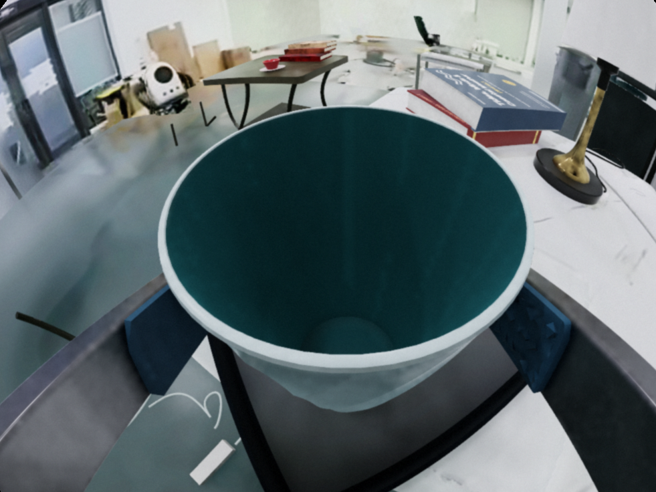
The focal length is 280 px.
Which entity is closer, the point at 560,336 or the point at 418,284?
the point at 560,336

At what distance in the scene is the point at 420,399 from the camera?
0.152 meters

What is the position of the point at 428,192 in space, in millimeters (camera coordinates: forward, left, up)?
(93, -35, 19)

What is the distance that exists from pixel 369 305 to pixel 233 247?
0.092m

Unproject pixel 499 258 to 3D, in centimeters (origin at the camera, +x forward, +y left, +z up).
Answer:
(5.7, -4.0, -0.3)

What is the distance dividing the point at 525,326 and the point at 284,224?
0.296ft

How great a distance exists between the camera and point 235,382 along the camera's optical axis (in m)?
0.162

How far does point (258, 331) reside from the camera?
4.06 inches

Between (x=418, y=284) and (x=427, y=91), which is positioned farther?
(x=427, y=91)

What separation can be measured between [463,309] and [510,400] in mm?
113

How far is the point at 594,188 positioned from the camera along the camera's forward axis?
0.945ft

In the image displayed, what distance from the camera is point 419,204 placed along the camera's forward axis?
9.9 centimetres

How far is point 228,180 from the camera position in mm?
81

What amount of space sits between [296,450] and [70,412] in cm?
14.7

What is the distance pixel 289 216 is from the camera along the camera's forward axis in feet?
0.362

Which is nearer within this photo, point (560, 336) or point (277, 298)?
point (560, 336)

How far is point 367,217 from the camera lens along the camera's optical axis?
117 mm
